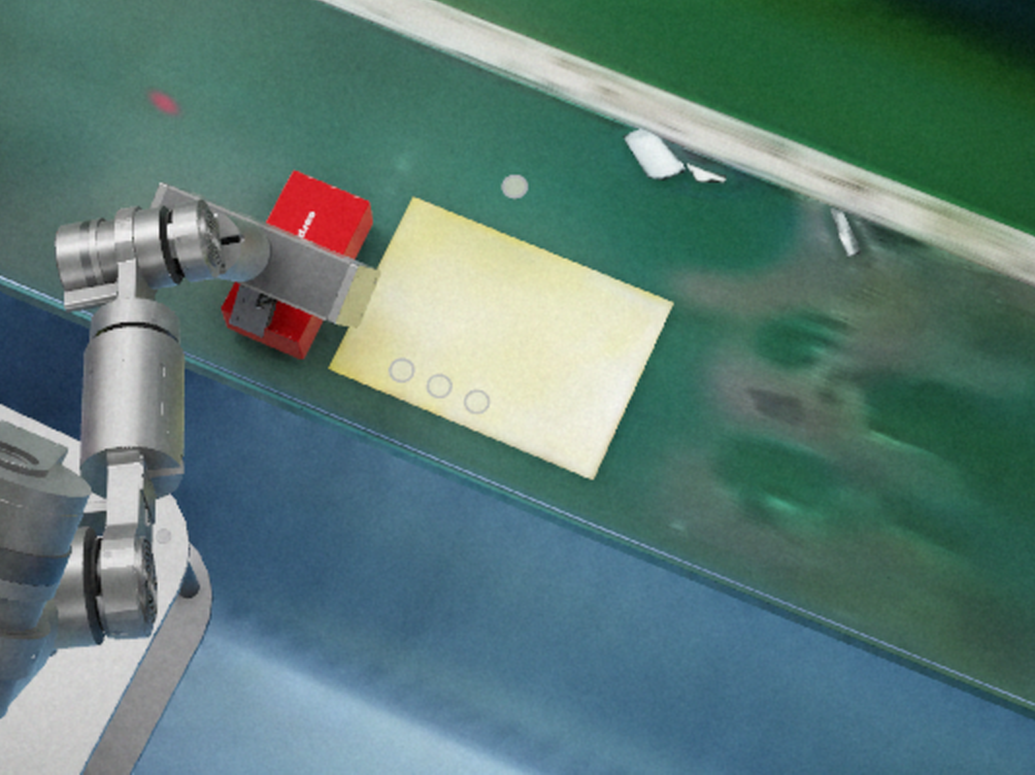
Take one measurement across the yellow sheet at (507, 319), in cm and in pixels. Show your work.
Actual size: about 15.0 cm
Edges: (463, 425), (537, 248)
Size in the image = sqrt((537 - 463)^2 + (425 - 248)^2) = 192 px
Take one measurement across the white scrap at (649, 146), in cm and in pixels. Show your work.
Actual size: about 4.7 cm
Edges: (638, 128), (669, 178)
Size in the image = sqrt((669 - 638)^2 + (178 - 128)^2) = 59 px
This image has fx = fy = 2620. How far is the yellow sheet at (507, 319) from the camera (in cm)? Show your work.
Distance from the camera = focal length * actual size / size in the image = 2620 * 15.0 / 192 = 204.7 cm
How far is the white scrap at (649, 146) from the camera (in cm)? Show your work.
Distance from the camera = focal length * actual size / size in the image = 2620 * 4.7 / 59 = 208.7 cm
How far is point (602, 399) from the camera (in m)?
1.945
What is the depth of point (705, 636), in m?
2.501
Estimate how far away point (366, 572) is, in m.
2.531
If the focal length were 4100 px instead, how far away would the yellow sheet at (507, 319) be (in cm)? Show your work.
Distance from the camera = focal length * actual size / size in the image = 4100 * 15.0 / 192 = 320.3 cm
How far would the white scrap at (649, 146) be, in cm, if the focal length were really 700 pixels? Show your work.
Distance from the camera = focal length * actual size / size in the image = 700 * 4.7 / 59 = 55.8 cm
